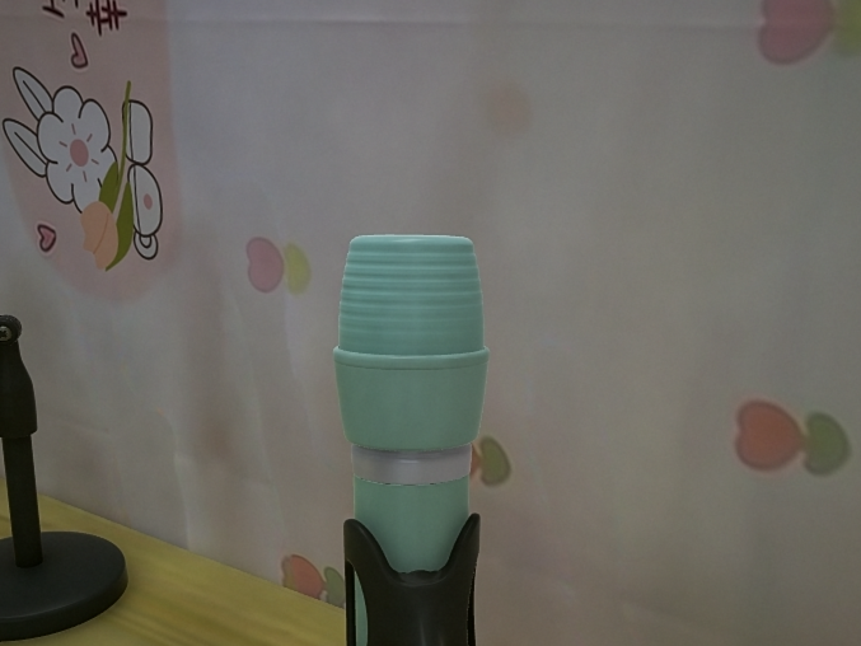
What width must the gripper clear to close on the mint green microphone near x=407, y=449, in millimeters?
Around 41 mm
Actual length of the mint green microphone near x=407, y=449, please. In millimeters, please.
Around 95 mm
What distance is the mint green microphone near x=407, y=449 from the camera at, in millimeters?
Around 273 mm
